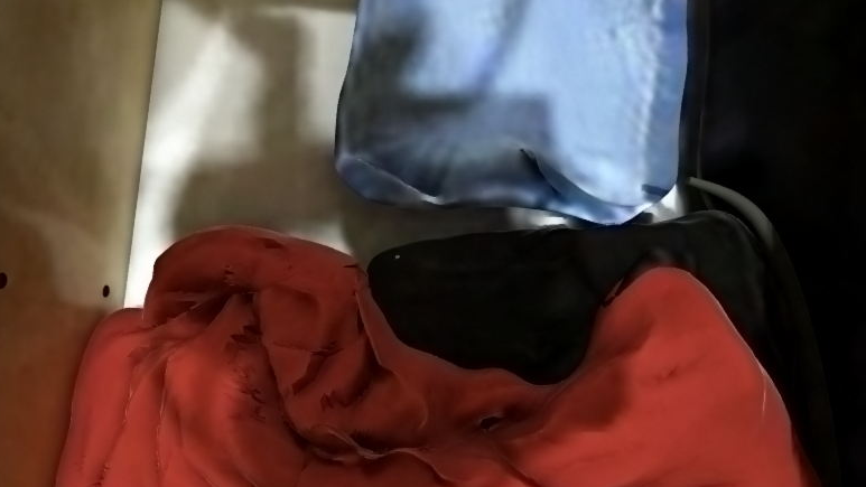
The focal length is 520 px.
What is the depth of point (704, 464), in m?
0.208
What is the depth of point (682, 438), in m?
0.203
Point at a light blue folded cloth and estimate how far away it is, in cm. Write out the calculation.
Position in the image: (553, 65)
Edge pixels: (355, 27), (687, 57)
Size in the image = √((687 − 355)² + (57 − 27)²) = 333 px
Real size ≈ 20.5 cm
Depth = focal length × real size ÷ size in the image = 520 × 20.5 ÷ 333 = 32.0 cm
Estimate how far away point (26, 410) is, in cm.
23.3
